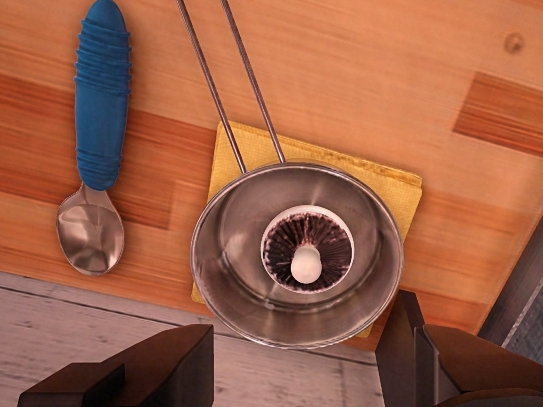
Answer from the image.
<question>How far from the camera would you say the silver metal vessel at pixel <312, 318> is, in cm?</question>
<answer>23.8 centimeters</answer>
<question>Seen from my wrist camera, is the spoon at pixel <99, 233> above or below my line, and how far, in cm?</question>
<answer>Up by 2.7 centimeters</answer>
<question>how much further does the gripper need to advance to be level with point <257, 297>
Report lengths in cm.</question>
<answer>12.9 centimeters</answer>
<question>Point <68, 238> within 40 centimeters of the fingers' ends? (Y/N)</question>
<answer>Y</answer>
